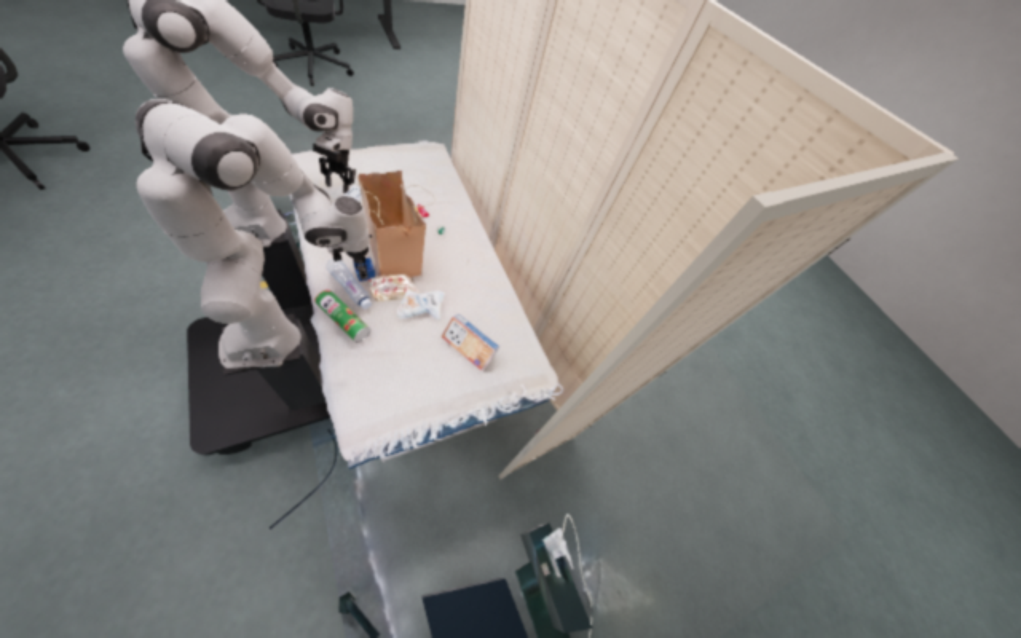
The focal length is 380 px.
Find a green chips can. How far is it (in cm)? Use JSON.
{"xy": [353, 327], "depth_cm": 122.2}
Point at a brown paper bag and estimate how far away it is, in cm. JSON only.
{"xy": [396, 232], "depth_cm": 124.0}
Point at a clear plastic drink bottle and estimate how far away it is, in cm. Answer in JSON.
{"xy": [358, 292], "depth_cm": 130.1}
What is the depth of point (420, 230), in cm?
126.3
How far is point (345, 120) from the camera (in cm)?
129.4
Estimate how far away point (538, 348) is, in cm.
139.5
